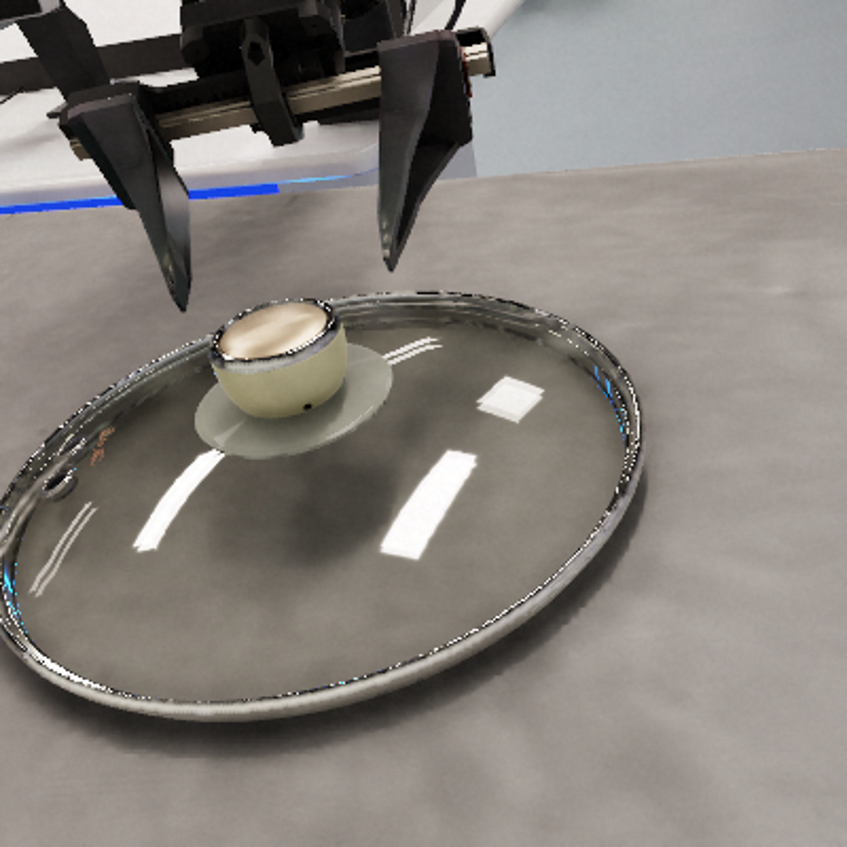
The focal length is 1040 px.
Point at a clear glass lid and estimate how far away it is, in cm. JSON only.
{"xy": [397, 496], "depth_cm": 31.1}
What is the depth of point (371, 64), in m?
0.404
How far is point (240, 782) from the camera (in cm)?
27.0
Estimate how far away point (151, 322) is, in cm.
52.2
